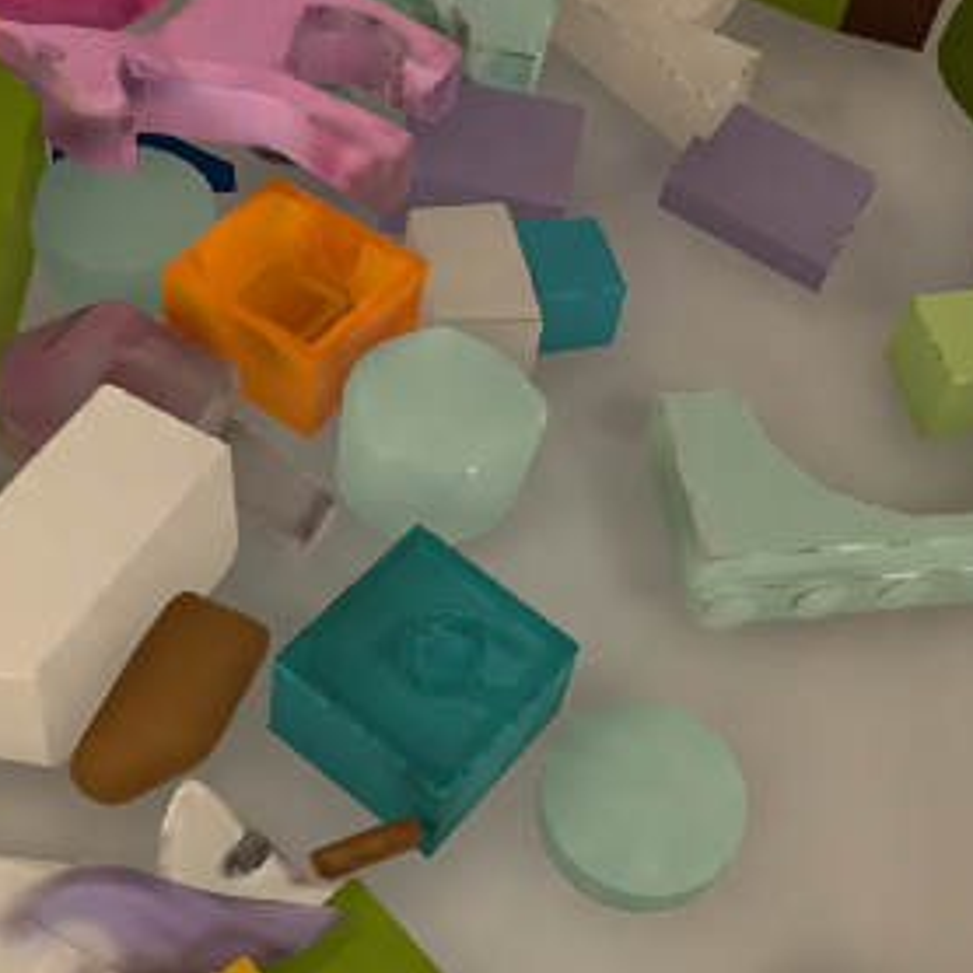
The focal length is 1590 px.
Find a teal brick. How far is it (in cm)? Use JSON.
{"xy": [460, 663], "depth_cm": 11.4}
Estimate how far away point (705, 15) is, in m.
0.182
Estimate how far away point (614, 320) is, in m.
0.149
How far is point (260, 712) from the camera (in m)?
0.122
